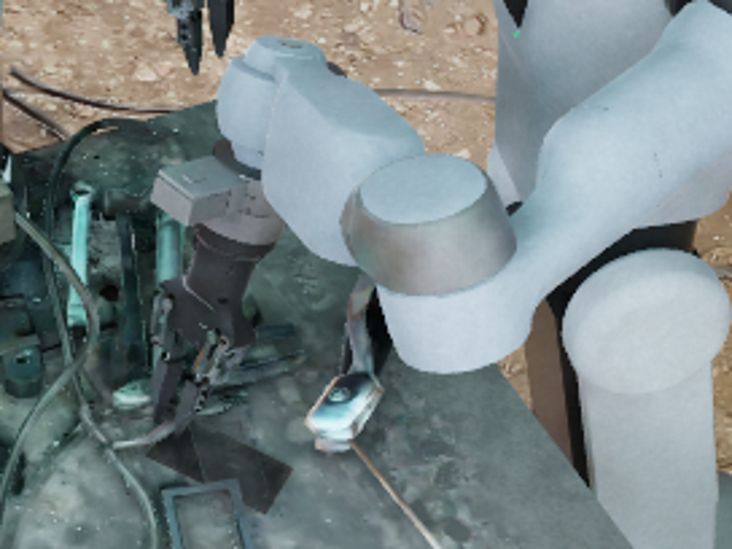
I need to know which of pixel [324, 90] and pixel [631, 415] is farther from the camera.
A. pixel [324, 90] B. pixel [631, 415]
Answer: B
Say which is nearer to the lens: pixel [434, 257] or pixel [396, 499].
A. pixel [434, 257] B. pixel [396, 499]
Answer: A
How much distance separates the camera from pixel [257, 108]?
A. 1.68 meters B. 0.92 meters C. 3.10 meters
Answer: A
Using depth, how far is pixel [275, 361] from pixel [257, 108]?
A. 0.57 meters B. 0.30 meters C. 1.07 meters
Answer: B
Tell me the distance between the camera and pixel [230, 235].
A. 0.82 meters B. 1.74 meters
Answer: B
Distance of pixel [275, 361] from the lens?
A. 0.47 meters B. 0.23 meters C. 1.91 meters D. 0.95 meters
Answer: C
Let me check the distance from pixel [631, 415] to pixel [230, 235].
A. 0.47 meters B. 0.90 meters C. 1.70 meters
Answer: A
